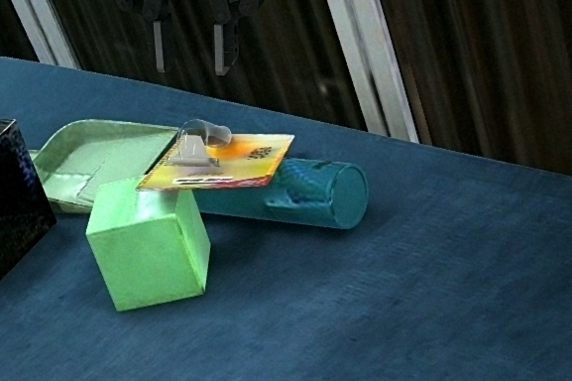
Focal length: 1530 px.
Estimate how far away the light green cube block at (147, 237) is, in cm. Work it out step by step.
Actual size ≈ 9.5 cm
Edges: (134, 177), (162, 302)
Size in the image = √((162 − 134)² + (302 − 177)²) = 128 px
Distance = focal length × actual size ÷ size in the image = 1530 × 9.5 ÷ 128 = 113.6 cm
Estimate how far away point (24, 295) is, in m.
1.18
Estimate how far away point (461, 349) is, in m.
0.95
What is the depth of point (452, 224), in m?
1.06
